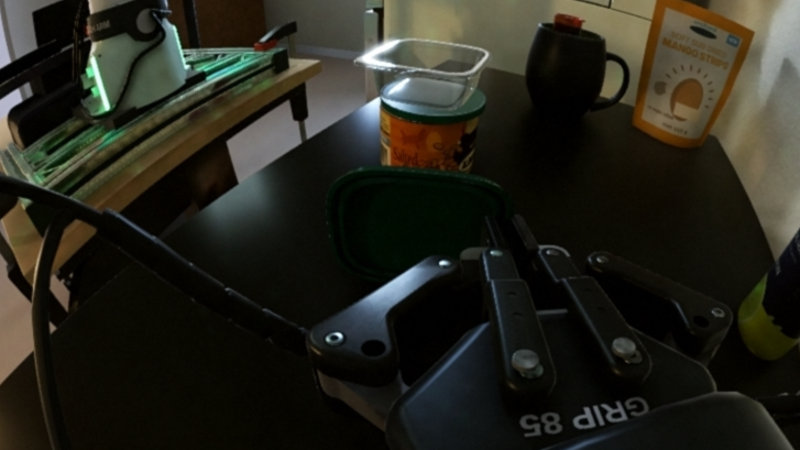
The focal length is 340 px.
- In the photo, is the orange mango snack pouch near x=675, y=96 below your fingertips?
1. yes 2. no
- 2
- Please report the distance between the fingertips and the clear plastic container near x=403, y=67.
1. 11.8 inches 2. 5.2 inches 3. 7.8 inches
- 2
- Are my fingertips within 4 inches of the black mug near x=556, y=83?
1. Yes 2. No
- 2
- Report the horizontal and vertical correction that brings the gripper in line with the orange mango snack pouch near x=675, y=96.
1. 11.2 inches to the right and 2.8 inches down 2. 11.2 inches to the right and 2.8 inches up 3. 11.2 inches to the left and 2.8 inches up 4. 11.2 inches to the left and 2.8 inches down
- 2
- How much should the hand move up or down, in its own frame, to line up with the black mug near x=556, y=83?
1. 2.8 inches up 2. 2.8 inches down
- 1
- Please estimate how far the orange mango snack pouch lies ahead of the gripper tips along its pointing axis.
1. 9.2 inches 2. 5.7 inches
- 1
